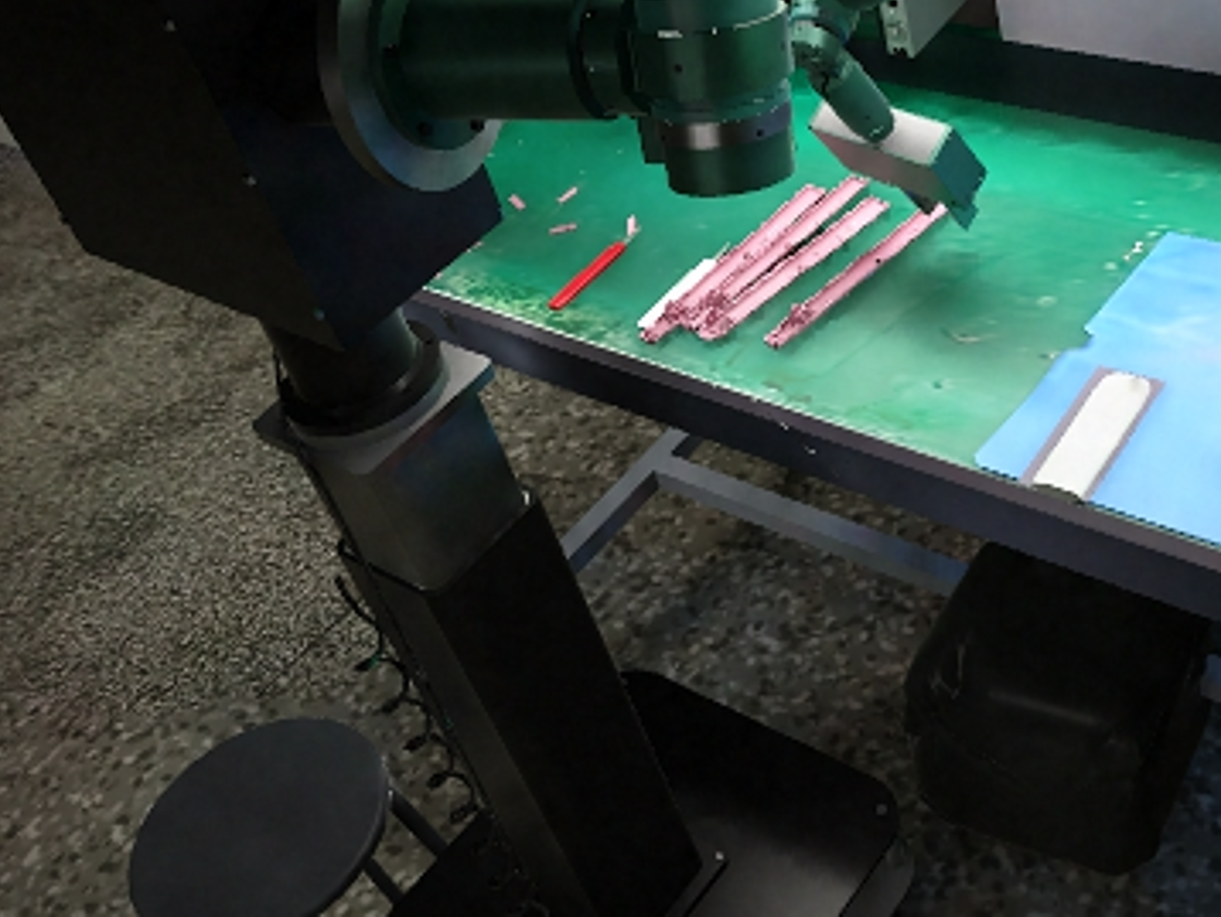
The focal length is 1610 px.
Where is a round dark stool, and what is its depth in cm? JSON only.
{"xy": [305, 782], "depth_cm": 185.3}
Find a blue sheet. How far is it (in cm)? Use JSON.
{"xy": [1185, 322], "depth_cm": 150.9}
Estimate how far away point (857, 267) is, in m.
1.676
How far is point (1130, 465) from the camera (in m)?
1.387
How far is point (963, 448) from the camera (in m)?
1.451
